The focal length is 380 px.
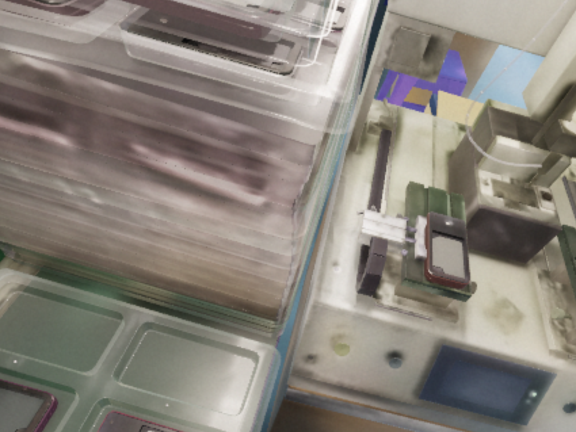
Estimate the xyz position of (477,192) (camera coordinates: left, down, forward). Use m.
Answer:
(-0.286, -0.030, 0.543)

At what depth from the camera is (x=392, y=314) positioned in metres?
0.485

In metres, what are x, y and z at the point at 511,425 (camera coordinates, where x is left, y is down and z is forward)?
(-0.326, 0.305, 0.489)

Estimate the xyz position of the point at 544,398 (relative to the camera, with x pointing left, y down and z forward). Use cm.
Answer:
(-35.9, 25.6, 47.1)

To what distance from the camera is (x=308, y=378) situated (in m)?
0.515

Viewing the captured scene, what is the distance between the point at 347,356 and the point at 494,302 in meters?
0.230

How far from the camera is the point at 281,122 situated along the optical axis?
0.250 m

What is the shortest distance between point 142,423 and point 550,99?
59.4 centimetres

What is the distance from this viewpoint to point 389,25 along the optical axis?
547 millimetres

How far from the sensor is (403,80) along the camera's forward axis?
1.601 meters

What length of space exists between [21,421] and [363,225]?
1.331 feet

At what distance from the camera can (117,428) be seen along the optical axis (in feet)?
1.143

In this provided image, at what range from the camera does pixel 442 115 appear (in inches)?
44.66

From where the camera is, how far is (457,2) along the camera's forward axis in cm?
49.4

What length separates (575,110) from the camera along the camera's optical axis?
44.5cm
